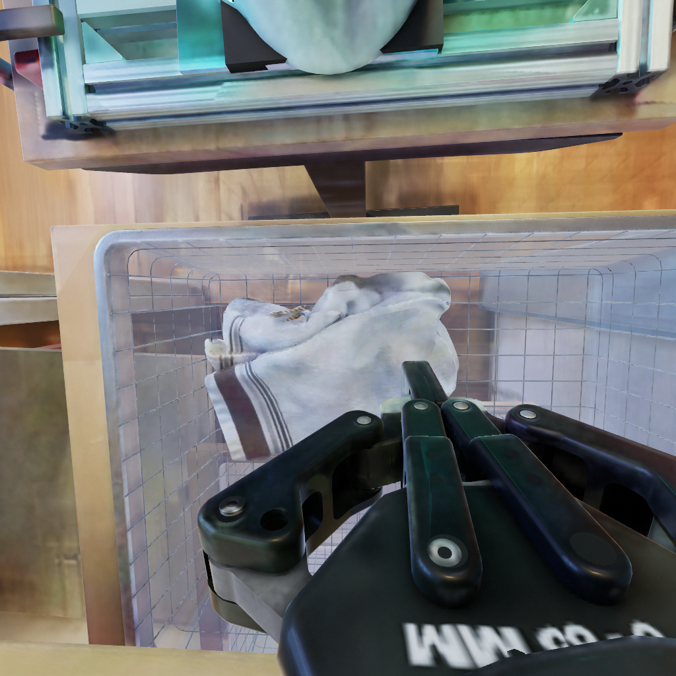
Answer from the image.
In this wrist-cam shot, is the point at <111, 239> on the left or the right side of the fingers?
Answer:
left
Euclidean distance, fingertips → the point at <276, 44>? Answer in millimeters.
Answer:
288 mm
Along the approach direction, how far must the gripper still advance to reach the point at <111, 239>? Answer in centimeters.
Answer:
17.7 cm
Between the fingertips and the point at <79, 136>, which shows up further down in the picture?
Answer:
the fingertips
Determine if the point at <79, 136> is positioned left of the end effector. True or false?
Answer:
true
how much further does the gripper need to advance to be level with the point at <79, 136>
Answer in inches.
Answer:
10.5 in
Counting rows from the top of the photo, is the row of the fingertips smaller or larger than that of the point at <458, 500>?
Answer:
smaller
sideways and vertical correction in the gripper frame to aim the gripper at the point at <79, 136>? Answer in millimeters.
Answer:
left: 279 mm, up: 127 mm
